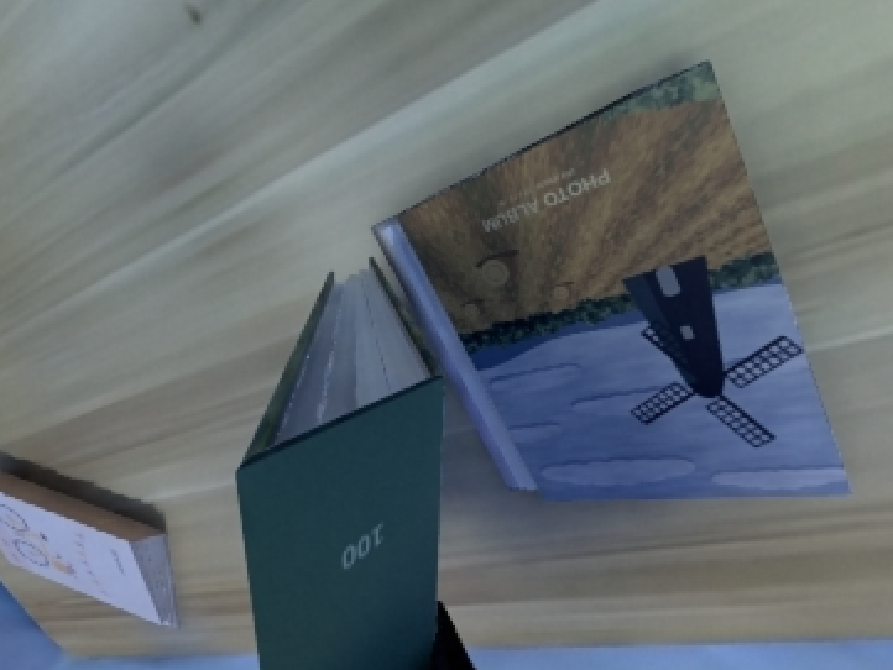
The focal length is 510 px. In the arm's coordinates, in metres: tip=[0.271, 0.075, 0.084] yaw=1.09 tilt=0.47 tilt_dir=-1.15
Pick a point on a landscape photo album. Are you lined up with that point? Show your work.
Landscape photo album: at (664, 339)
Where the gripper would land: (382, 619)
Gap right in the picture ≈ 0.084 m
Gap up in the picture ≈ 0.061 m
Picture right, in the arm's axes = (cos(yaw), sin(yaw)) = (cos(1.09), sin(1.09)) = (0.462, 0.887)
Picture up, in the arm's axes = (-sin(yaw), cos(yaw)) = (-0.887, 0.462)
Move = gap right × picture right + gap up × picture up = 0.084 × (0.462, 0.887) + 0.061 × (-0.887, 0.462) = (-0.015, 0.103) m
Goal = tip + move = (0.271, 0.075) + (-0.015, 0.103) = (0.256, 0.178) m
Distance to move = √((-0.015)² + 0.103²) = 0.104 m
Lined up (within 0.02 m)? 0.104 ≥ 0.02, so no
